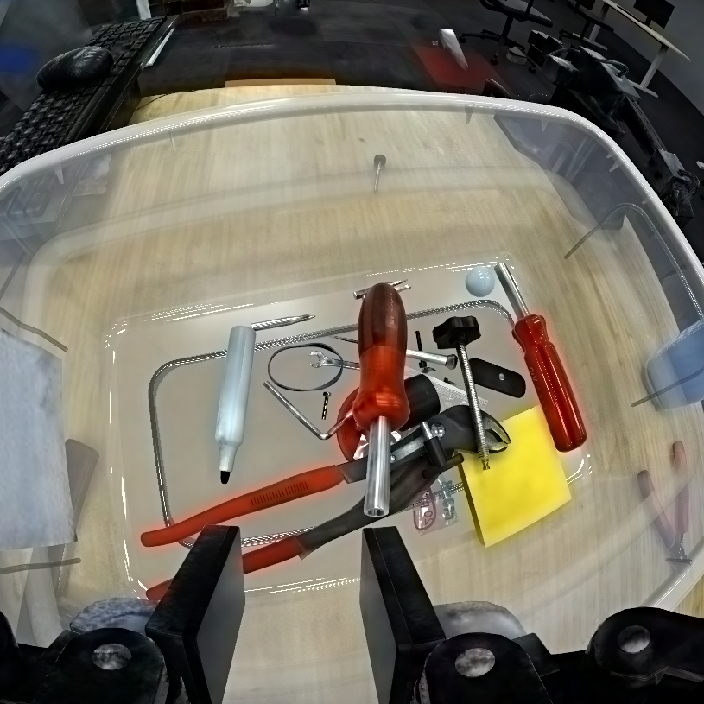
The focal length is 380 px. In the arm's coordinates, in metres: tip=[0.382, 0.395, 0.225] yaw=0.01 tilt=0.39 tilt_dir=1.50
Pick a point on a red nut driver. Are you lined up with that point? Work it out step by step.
Red nut driver: at (529, 325)
Spot straight below the gripper: (295, 518)
Gap right in the picture ≈ 0.169 m
Gap up in the picture ≈ 0.118 m
Picture right, in the arm's axes = (cos(yaw), sin(yaw)) = (cos(0.01), sin(0.01)) = (1.000, 0.010)
Picture up, in the arm's axes = (-sin(yaw), cos(yaw)) = (-0.010, 1.000)
Move = gap right × picture right + gap up × picture up = 0.169 × (1.000, 0.010) + 0.118 × (-0.010, 1.000) = (0.168, 0.120) m
Target = tip + move = (0.382, 0.395) + (0.168, 0.120) = (0.550, 0.515) m
Distance to move = √(0.168² + 0.120²) = 0.206 m
Lined up (within 0.02 m)? 0.206 ≥ 0.02, so no
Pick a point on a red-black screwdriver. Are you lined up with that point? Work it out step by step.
Red-black screwdriver: at (383, 341)
Spot straight below the gripper: (295, 518)
Gap right in the picture ≈ 0.048 m
Gap up in the picture ≈ 0.098 m
Picture right, in the arm's axes = (cos(yaw), sin(yaw)) = (cos(0.01), sin(0.01)) = (1.000, 0.010)
Picture up, in the arm's axes = (-sin(yaw), cos(yaw)) = (-0.010, 1.000)
Move = gap right × picture right + gap up × picture up = 0.048 × (1.000, 0.010) + 0.098 × (-0.010, 1.000) = (0.047, 0.098) m
Target = tip + move = (0.382, 0.395) + (0.047, 0.098) = (0.429, 0.493) m
Distance to move = √(0.047² + 0.098²) = 0.109 m
Lined up (within 0.02 m)? 0.109 ≥ 0.02, so no
